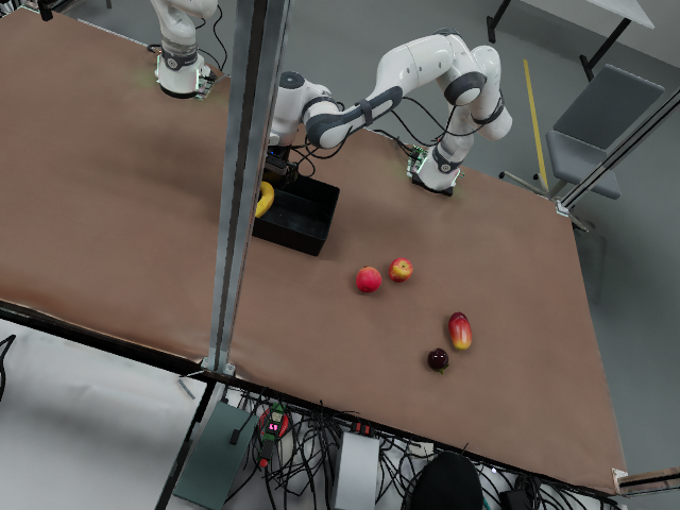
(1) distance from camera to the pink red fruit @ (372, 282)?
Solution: 4.0 ft.
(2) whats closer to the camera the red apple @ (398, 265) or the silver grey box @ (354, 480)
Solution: The silver grey box.
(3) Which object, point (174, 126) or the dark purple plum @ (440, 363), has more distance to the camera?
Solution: Point (174, 126).
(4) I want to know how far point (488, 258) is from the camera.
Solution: 5.0 ft.
